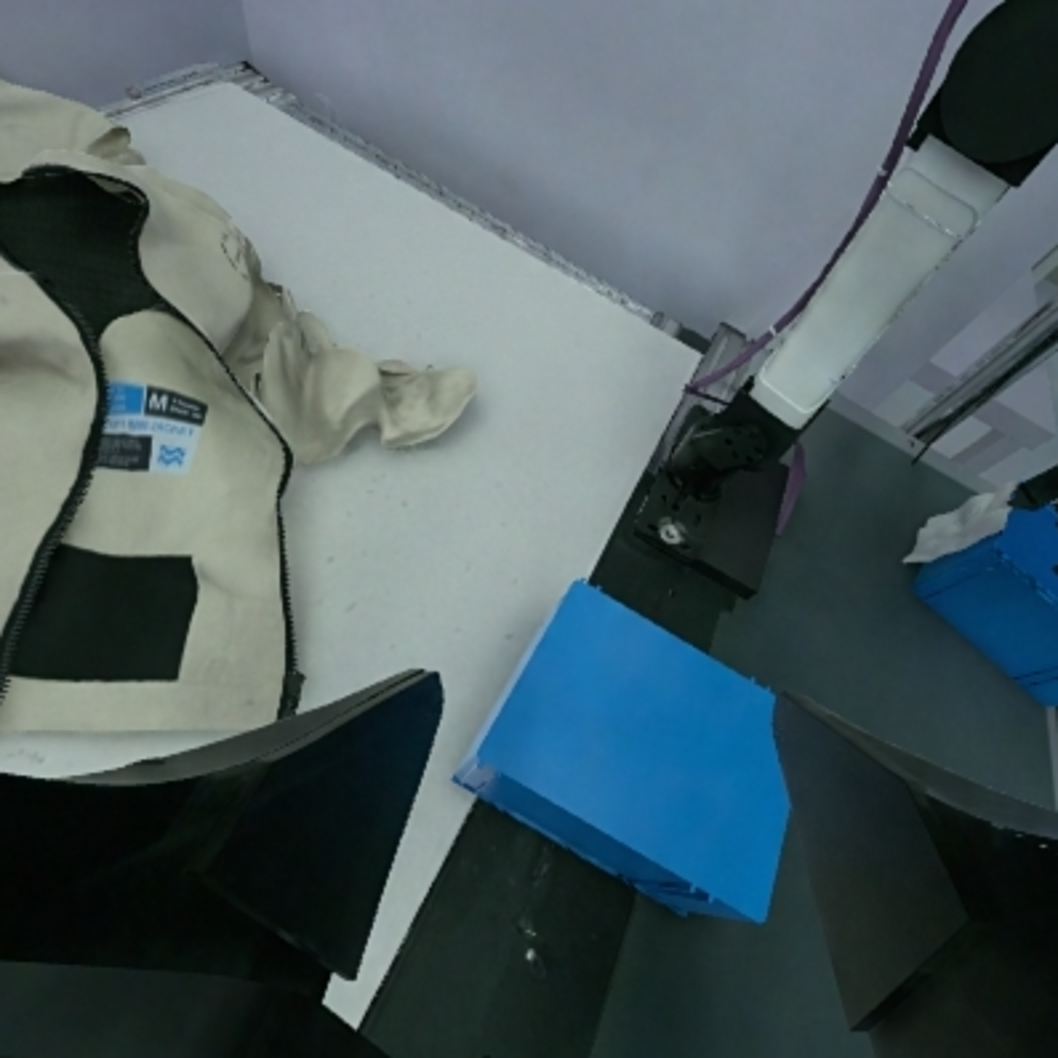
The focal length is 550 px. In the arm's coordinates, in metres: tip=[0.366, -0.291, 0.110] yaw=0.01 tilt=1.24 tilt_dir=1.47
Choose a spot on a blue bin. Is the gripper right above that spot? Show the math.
Blue bin: pixel (683, 726)
Spot straight below the gripper: (490, 768)
Gap right in the image ~ 0.119 m
Gap up in the image ~ 0.035 m
Image right, in the arm's axes = (cos(yaw), sin(yaw)) = (cos(0.01), sin(0.01)) = (1.000, 0.010)
Image up, in the arm's axes = (-sin(yaw), cos(yaw)) = (-0.010, 1.000)
Move = gap right * image right + gap up * image up = 0.119 * (1.000, 0.010) + 0.035 * (-0.010, 1.000) = (0.119, 0.036) m
New position = tip + move = (0.366, -0.291) + (0.119, 0.036) = (0.485, -0.255) m
Length of the move = sqrt(0.119**2 + 0.036**2) = 0.124 m
Lined up (within 0.02 m)? 0.124 >= 0.02, so no
